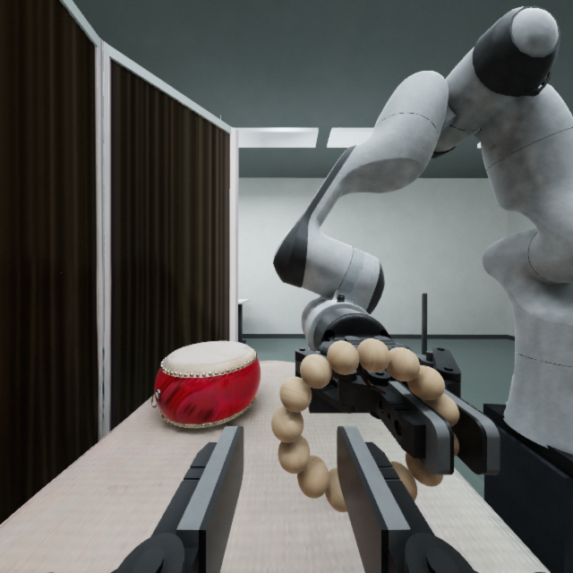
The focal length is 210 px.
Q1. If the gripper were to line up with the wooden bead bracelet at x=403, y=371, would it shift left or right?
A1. The side of the gripper that the wooden bead bracelet at x=403, y=371 is on is the right.

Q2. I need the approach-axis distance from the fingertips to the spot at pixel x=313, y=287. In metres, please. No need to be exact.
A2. The axial distance from the jaws to the spot at pixel x=313, y=287 is 0.25 m.

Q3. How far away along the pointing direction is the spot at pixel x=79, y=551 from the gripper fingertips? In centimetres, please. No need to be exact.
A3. The remaining forward travel before the fingers are even with the spot at pixel x=79, y=551 is 15 cm.

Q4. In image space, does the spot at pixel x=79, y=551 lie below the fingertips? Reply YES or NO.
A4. YES.

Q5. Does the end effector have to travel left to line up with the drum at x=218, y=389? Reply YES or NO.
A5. YES

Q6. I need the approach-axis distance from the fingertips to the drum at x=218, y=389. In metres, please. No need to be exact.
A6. The forward offset of the drum at x=218, y=389 from the gripper's fingertips along the gripper's axis is 0.33 m.

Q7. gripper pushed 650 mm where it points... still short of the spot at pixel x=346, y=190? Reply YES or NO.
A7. NO

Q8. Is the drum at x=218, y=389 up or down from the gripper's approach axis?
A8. To aim directly at the drum at x=218, y=389, the end effector must shift, in its own frame, down.

